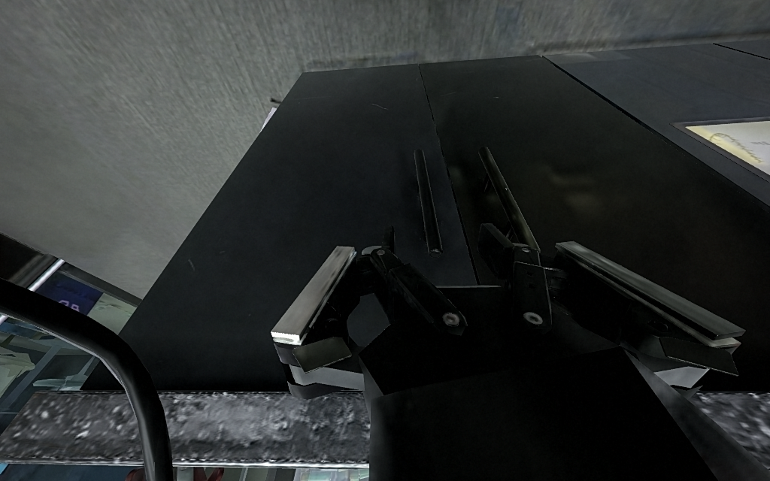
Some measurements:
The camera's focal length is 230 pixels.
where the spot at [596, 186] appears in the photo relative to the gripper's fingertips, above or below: above
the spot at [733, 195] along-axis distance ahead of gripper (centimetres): 10
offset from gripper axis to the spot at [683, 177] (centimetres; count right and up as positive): [+31, +2]
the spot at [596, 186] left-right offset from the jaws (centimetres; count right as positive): +21
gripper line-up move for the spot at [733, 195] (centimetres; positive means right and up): [+34, +0]
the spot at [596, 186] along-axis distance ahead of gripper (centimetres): 12
